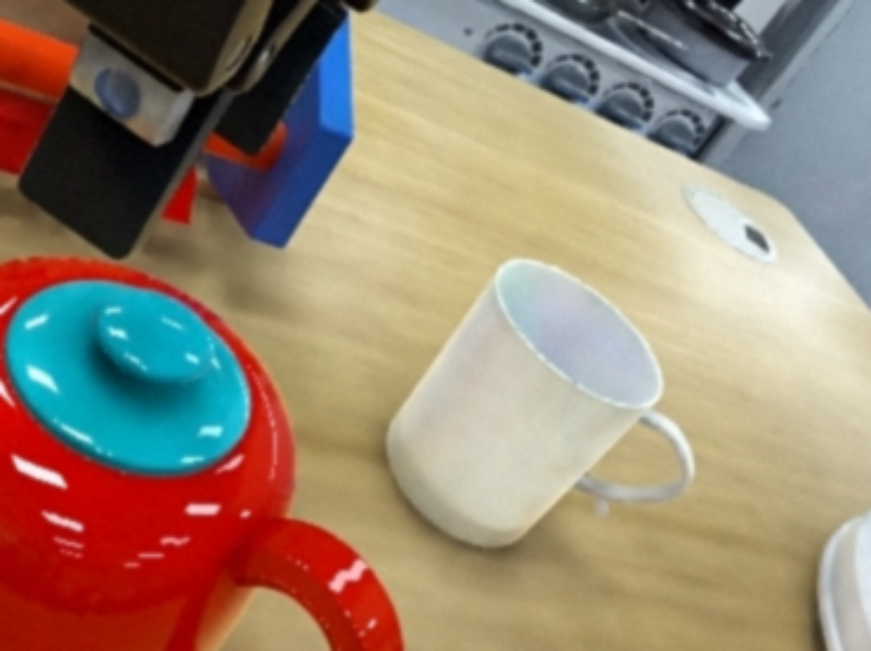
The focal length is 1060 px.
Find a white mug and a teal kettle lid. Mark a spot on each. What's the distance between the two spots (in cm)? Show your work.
White mug: pixel (456, 451), depth ≈ 36.8 cm
Teal kettle lid: pixel (161, 409), depth ≈ 22.5 cm
Difference in the image plane ≈ 8.1 cm
Depth difference = 36.8 − 22.5 = 14.3 cm
Distance = √(difference in the image plane² + depth difference²) = √(8.1² + 14.3²) = 16.4 cm
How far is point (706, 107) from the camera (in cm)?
108.8
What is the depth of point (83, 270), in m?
0.254
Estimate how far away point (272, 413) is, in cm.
25.2
